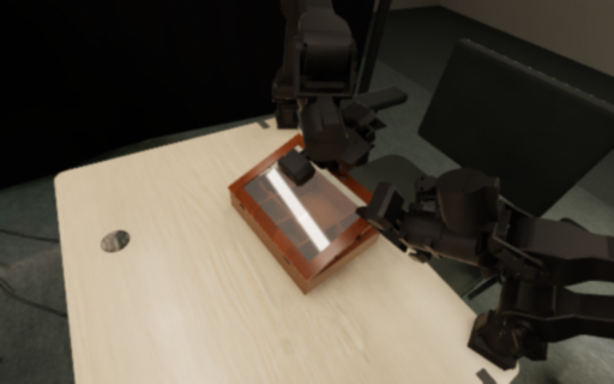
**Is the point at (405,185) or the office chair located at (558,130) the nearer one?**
The office chair located at (558,130).

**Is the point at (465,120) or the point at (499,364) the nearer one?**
The point at (499,364).

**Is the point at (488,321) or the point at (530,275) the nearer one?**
The point at (530,275).

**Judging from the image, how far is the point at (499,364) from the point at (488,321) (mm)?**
Approx. 79 mm.

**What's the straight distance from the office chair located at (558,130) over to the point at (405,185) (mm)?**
Approx. 405 mm.

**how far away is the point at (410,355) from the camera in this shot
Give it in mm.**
Approx. 486 mm.

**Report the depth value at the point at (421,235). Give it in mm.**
Approx. 436 mm.

